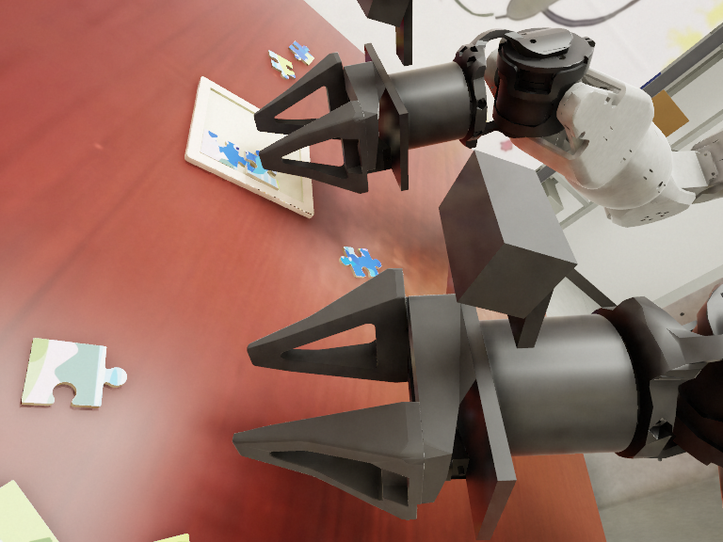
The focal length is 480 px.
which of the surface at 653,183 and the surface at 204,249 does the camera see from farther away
The surface at 653,183, it's more distant.
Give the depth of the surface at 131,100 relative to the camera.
Roughly 33.6 centimetres from the viewpoint.
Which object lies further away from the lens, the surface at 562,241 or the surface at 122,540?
The more distant is the surface at 122,540.
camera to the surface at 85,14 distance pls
35.6 centimetres from the camera.
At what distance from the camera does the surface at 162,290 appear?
I'd say 26.6 centimetres.
